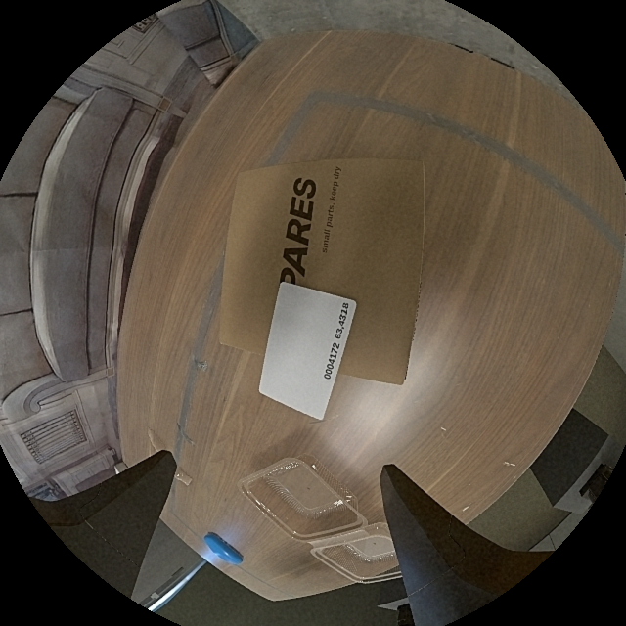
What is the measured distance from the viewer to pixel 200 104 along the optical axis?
0.301 meters

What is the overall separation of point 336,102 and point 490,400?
0.400 m

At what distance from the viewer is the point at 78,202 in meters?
0.218

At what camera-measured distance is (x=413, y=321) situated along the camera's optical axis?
0.436 feet

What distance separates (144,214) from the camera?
0.360 metres

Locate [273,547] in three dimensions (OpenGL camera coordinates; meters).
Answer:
(-0.080, -0.475, -0.299)

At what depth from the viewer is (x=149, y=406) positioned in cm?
38.4

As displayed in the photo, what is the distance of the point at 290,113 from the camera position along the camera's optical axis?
9.53 inches

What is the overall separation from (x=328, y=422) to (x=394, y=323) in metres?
0.163

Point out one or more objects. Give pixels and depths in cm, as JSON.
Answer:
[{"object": "clear clamshell container", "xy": [289, 479], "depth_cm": 26.7}, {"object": "blue case", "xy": [211, 541], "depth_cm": 34.0}, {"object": "white card", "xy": [313, 361], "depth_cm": 15.3}, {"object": "brown cardboard packing box", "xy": [327, 225], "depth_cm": 14.6}]

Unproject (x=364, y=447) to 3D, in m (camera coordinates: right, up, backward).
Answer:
(0.058, -0.152, -0.231)

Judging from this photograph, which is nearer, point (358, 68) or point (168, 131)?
point (358, 68)

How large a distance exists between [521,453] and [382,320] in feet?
0.861

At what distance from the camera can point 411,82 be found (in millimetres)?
181

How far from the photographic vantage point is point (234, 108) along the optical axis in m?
0.277

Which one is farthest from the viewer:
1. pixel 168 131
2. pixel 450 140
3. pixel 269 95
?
pixel 168 131

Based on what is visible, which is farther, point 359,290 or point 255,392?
point 255,392

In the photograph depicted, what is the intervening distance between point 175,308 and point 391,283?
325 mm
